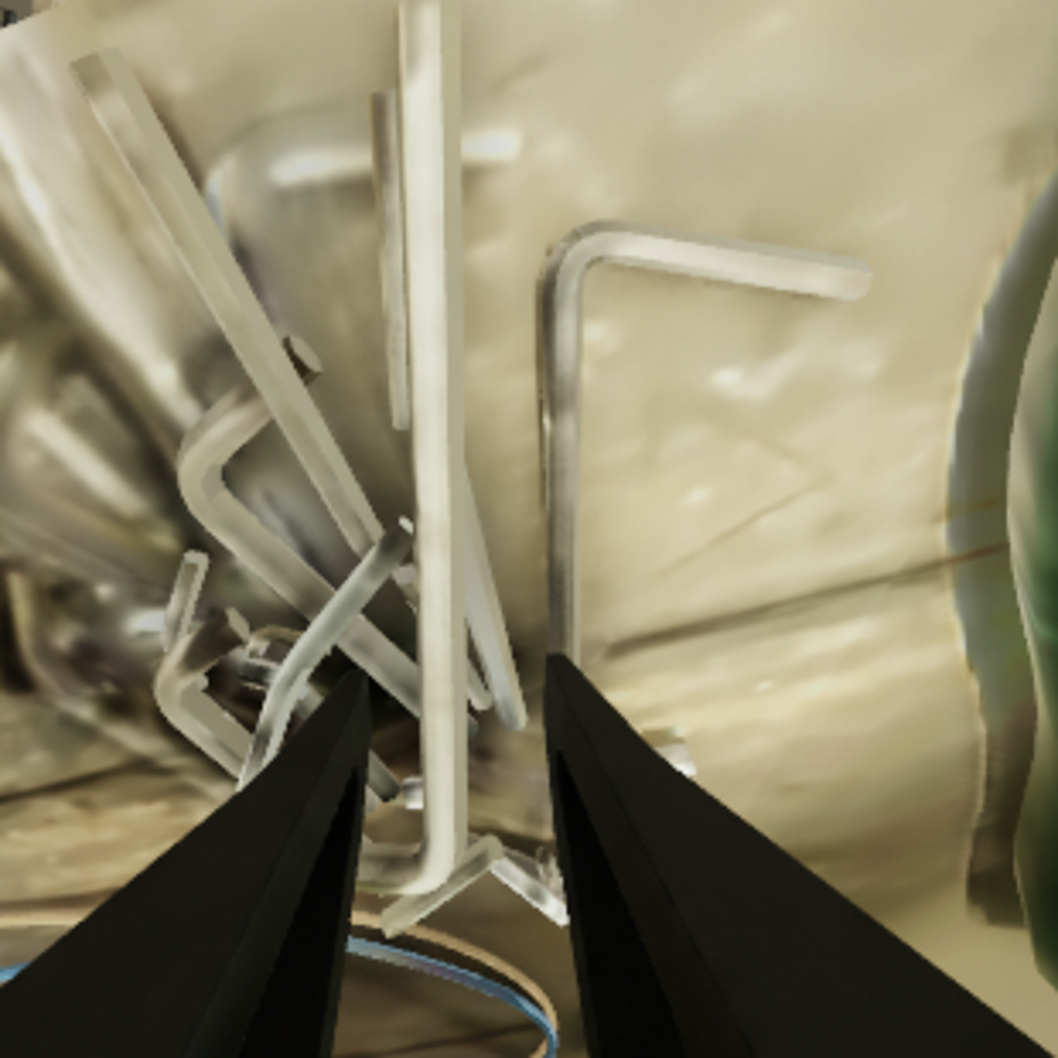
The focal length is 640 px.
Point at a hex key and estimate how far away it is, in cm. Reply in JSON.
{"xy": [383, 868], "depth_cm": 14.5}
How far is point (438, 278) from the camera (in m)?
0.099
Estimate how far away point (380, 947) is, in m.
0.190
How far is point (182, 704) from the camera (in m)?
0.135
